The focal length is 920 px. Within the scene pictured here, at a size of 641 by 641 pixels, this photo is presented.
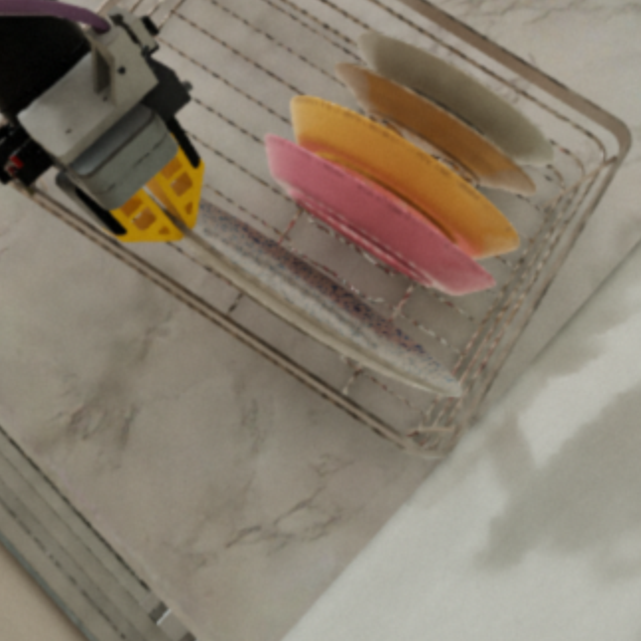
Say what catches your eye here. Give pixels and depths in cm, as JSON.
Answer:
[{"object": "metal wire dish rack", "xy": [584, 108], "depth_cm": 72.2}, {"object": "pink plate", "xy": [346, 193], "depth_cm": 58.6}, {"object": "small beige plate", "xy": [405, 108], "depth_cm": 64.4}, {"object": "large grey speckled plate", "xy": [380, 342], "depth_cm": 61.7}]

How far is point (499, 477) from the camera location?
0.54 meters

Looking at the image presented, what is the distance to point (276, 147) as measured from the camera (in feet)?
2.05

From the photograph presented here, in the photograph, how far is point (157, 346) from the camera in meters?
0.74

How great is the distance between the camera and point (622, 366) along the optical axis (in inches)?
19.90

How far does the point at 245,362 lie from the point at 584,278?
0.990 ft

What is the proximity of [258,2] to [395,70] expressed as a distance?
21.8cm

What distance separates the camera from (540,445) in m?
0.51

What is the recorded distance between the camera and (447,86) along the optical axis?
2.122 ft

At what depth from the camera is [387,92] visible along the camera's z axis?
64.3 cm

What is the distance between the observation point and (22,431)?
0.71m

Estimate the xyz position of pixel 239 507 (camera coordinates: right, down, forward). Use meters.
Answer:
(-0.064, 0.141, 0.719)

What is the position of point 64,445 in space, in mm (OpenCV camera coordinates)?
(-199, 95, 711)
